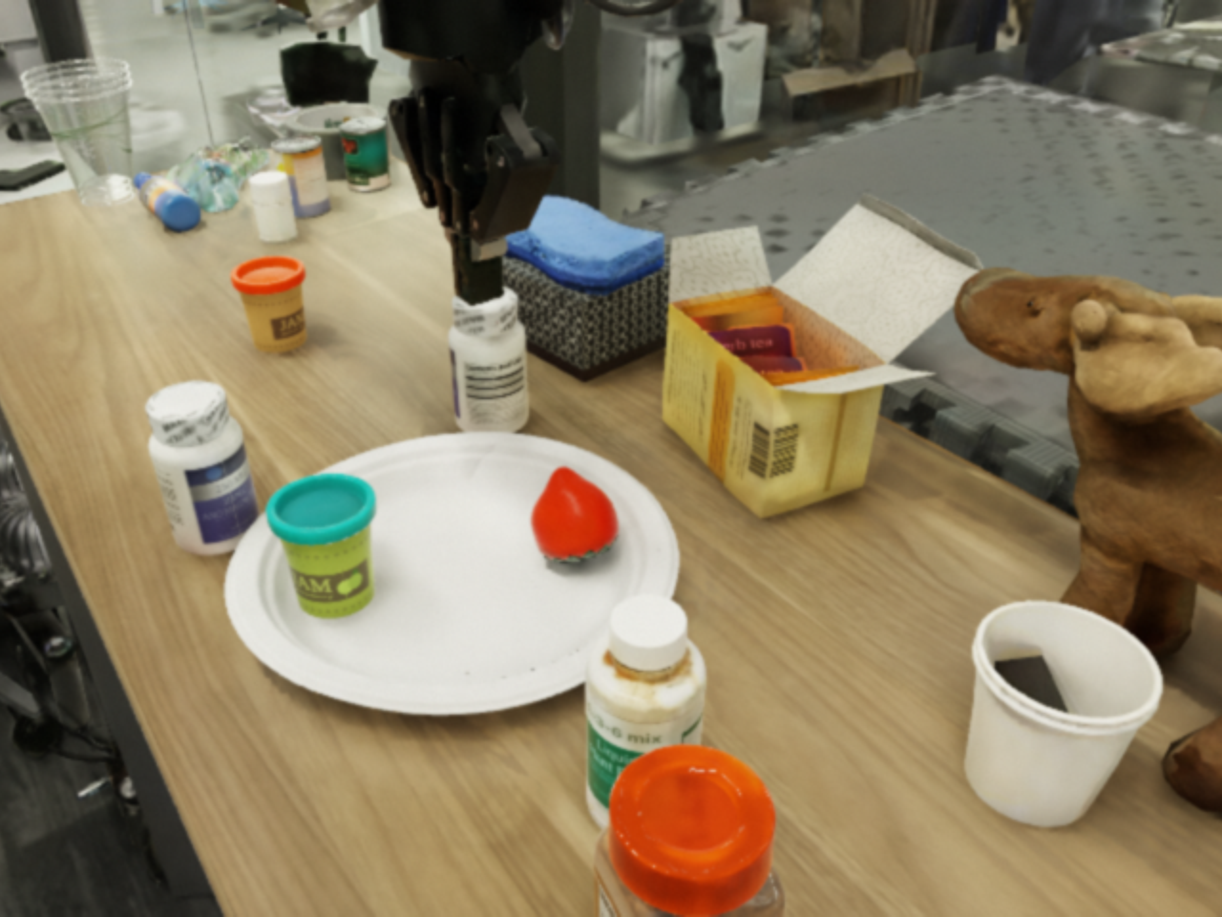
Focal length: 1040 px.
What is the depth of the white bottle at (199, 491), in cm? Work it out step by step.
Physical size: about 4.5 cm
Edges: (164, 500), (251, 479)
Apparent size = sqrt((251 - 164)^2 + (500 - 479)^2) = 89 px
Distance from the camera = focal length * physical size / apparent size = 1040 * 4.5 / 89 = 52.6 cm
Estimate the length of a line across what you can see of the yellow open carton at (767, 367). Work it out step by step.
Physical size: about 18.5 cm
Edges: (708, 467), (870, 194)
Apparent size = sqrt((870 - 708)^2 + (467 - 194)^2) = 317 px
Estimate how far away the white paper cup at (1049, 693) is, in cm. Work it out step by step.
Physical size: about 8.3 cm
Edges: (978, 796), (1102, 617)
Apparent size = sqrt((1102 - 978)^2 + (796 - 617)^2) = 218 px
Distance from the camera = focal length * physical size / apparent size = 1040 * 8.3 / 218 = 39.6 cm
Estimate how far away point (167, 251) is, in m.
0.910
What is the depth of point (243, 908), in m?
0.374
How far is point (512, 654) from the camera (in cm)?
47.5
